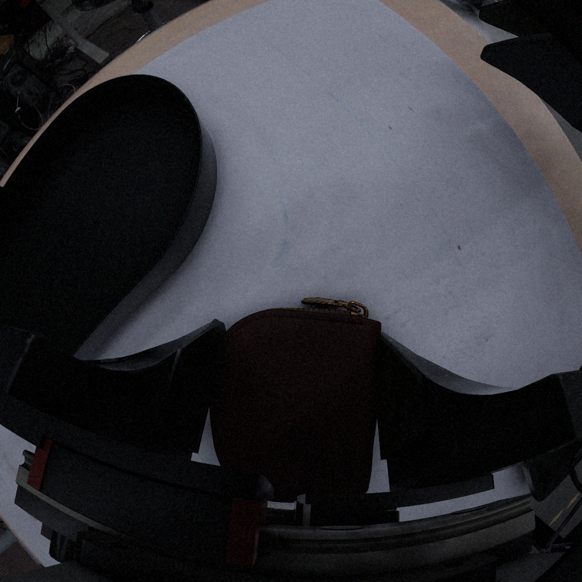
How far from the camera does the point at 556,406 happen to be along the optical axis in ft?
0.10

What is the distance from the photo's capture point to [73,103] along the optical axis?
0.13 m

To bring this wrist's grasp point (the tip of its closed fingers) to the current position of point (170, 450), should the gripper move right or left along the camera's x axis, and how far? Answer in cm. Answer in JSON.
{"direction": "left", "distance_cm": 4.7}

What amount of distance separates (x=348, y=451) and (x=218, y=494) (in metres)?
0.12

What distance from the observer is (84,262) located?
6.28 inches

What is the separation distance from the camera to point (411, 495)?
60mm

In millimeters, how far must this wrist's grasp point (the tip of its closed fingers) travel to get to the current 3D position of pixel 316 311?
12

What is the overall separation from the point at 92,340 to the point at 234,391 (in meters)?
0.09

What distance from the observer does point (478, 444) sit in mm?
50

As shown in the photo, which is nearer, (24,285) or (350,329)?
(350,329)

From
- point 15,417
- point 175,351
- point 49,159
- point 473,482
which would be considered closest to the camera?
point 15,417

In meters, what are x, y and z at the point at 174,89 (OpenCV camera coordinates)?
(-0.071, -0.122, 0.133)

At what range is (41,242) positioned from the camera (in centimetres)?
16.0

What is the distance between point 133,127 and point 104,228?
0.07m

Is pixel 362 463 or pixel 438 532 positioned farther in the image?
pixel 362 463

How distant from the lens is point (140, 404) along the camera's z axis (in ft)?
0.23

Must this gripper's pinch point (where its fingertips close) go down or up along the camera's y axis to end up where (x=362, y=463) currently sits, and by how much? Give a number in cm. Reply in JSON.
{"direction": "down", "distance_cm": 7.2}

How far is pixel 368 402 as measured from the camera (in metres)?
0.13

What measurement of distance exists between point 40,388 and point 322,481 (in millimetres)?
138

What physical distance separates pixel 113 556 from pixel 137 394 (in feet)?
0.19

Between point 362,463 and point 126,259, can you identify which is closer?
point 362,463

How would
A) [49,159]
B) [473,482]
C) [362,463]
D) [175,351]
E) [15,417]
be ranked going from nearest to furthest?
[15,417]
[473,482]
[175,351]
[362,463]
[49,159]

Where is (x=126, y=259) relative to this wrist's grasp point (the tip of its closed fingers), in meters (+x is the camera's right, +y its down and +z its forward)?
(-0.107, -0.037, 0.017)

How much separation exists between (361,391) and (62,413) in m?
0.12

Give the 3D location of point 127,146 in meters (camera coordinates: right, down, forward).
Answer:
(-0.114, -0.100, 0.159)

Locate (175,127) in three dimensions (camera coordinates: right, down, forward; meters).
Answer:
(-0.077, -0.108, 0.158)

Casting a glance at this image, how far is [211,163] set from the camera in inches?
5.80
